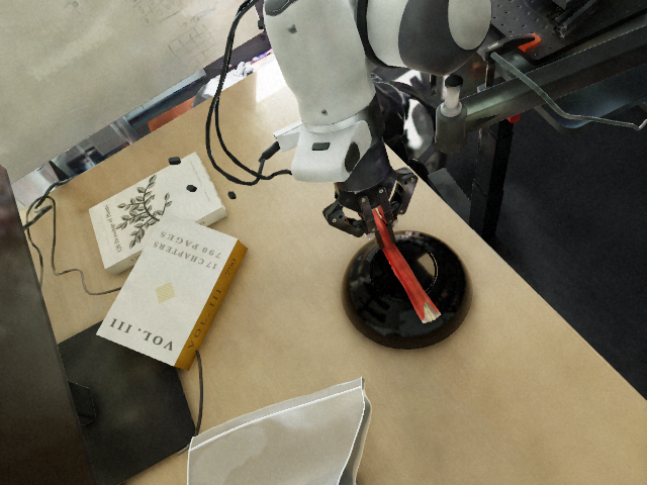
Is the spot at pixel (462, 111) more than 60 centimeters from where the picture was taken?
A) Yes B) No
B) No
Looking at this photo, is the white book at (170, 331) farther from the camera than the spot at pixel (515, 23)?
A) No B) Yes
A) No
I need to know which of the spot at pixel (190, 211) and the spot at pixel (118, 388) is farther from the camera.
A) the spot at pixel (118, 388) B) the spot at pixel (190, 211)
B) the spot at pixel (190, 211)
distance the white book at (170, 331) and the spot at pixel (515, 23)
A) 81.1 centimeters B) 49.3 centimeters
A) 81.1 centimeters
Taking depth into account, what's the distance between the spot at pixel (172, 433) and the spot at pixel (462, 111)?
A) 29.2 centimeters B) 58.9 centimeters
B) 58.9 centimeters
